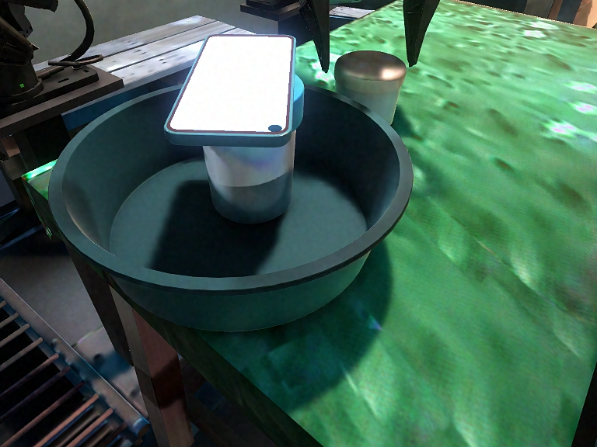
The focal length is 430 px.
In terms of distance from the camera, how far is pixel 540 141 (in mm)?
483

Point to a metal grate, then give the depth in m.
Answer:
(141, 424), 0.805 m

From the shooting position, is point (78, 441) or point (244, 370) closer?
point (244, 370)

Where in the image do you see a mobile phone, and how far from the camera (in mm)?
(224, 83), 299 mm

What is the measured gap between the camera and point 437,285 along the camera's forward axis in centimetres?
33.0

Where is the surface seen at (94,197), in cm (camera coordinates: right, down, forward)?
(-16.4, -2.1, 33.9)

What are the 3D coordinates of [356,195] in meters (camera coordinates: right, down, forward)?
(0.052, -0.025, 0.398)

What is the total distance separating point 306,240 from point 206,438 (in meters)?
0.64

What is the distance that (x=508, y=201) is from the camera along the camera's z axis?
0.41 metres

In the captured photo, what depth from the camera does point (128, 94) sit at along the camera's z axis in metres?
1.42

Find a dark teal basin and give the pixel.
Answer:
(212, 261)

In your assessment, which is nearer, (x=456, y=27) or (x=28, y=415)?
(x=456, y=27)

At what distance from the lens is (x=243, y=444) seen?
2.238 ft

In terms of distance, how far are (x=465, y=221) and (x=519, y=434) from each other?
18.0 centimetres

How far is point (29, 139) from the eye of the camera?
1.727ft

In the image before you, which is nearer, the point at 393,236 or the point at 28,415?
the point at 393,236

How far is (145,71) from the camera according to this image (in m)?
1.06

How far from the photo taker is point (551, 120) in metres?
0.52

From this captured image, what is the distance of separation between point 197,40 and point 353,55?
88.8 centimetres

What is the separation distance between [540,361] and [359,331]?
4.54 inches
